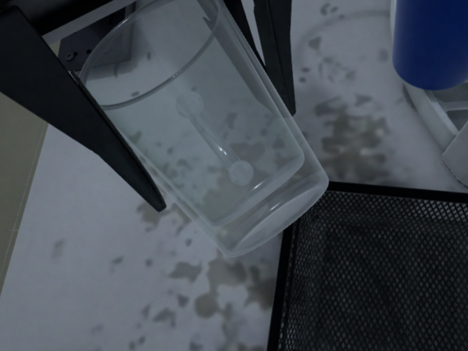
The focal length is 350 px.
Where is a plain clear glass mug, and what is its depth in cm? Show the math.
Position in the image: (211, 115)
Endpoints: (132, 13), (287, 226)
Apparent span = sqrt((287 - 132)^2 + (226 - 13)^2) = 263 px
True span: about 8.8 cm
Depth = focal length * true span / apparent span = 350 * 8.8 / 263 = 11.7 cm
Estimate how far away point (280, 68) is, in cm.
14.2
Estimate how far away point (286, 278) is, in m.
0.210
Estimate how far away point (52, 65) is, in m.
0.095
